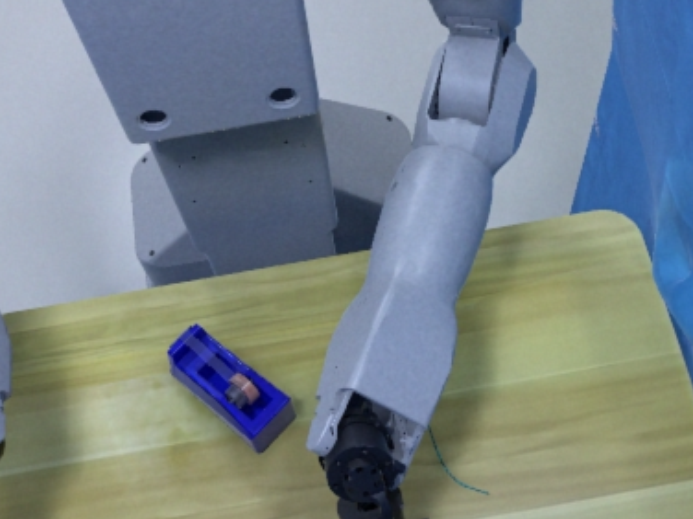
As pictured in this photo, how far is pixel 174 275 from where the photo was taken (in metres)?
1.689

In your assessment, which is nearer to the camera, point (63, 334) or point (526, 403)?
point (526, 403)

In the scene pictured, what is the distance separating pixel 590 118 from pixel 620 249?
101.5cm

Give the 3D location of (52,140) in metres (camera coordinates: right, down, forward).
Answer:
(-0.639, -0.258, 2.214)

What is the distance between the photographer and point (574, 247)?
1.191m

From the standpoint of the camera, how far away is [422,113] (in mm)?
1054

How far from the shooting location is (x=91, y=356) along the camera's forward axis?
3.850 ft

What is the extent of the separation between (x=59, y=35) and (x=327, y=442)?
172.6 cm

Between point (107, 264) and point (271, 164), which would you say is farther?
point (107, 264)

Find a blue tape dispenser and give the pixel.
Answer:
(188,372)

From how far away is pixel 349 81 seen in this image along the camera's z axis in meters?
2.227

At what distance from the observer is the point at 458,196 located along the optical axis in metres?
0.985

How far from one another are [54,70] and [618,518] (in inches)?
67.33

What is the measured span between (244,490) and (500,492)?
273 mm

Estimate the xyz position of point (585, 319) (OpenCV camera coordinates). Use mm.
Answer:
(270, 68, 1150)

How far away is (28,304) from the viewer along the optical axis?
204.0 centimetres

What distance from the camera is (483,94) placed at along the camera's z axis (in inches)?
41.20

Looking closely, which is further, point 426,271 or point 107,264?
point 107,264
